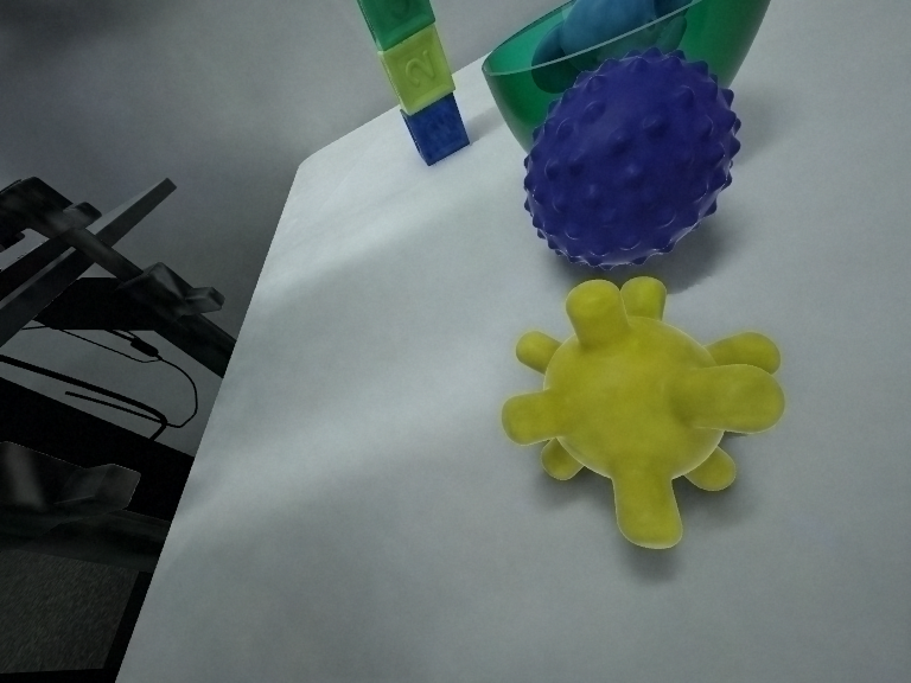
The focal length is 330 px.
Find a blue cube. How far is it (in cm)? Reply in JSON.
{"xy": [425, 128], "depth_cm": 35.9}
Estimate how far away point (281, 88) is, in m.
0.639
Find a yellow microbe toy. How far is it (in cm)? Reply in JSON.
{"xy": [624, 407], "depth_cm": 7.9}
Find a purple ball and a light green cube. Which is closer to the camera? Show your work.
Purple ball: at (671, 116), depth ≈ 11.3 cm
Light green cube: at (433, 81), depth ≈ 33.1 cm
Compare the depths: 11.3 < 33.1
Answer: purple ball
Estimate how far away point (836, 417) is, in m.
0.102
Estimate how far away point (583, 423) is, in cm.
8.6
